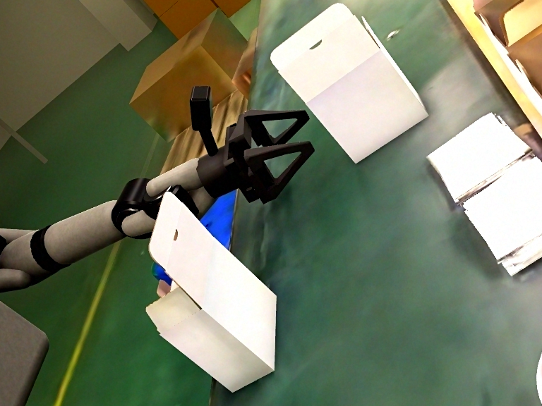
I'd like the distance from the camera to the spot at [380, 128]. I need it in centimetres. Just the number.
75.1

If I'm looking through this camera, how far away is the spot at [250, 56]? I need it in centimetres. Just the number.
229.4

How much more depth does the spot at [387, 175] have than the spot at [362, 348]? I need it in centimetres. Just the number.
16.3

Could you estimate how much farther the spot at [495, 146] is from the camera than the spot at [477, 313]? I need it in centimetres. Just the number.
10.8

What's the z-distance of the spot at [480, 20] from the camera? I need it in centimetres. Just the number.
56.4

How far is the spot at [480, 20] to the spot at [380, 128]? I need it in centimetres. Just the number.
21.0

